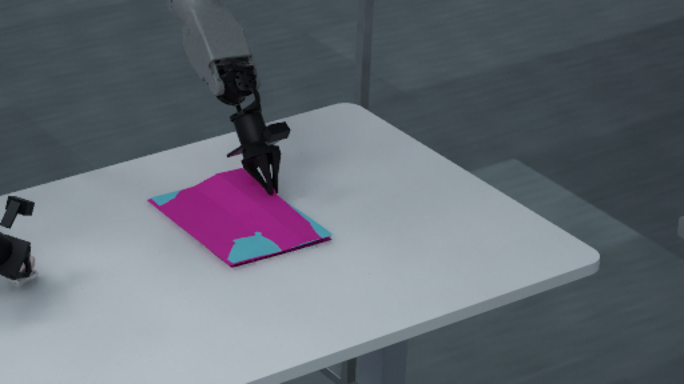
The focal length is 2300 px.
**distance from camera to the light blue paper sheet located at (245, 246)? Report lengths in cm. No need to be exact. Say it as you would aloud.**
Four hundred nineteen centimetres

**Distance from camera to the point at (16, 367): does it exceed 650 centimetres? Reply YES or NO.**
NO

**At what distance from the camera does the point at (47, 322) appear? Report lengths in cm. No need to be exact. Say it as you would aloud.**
Three hundred ninety-four centimetres

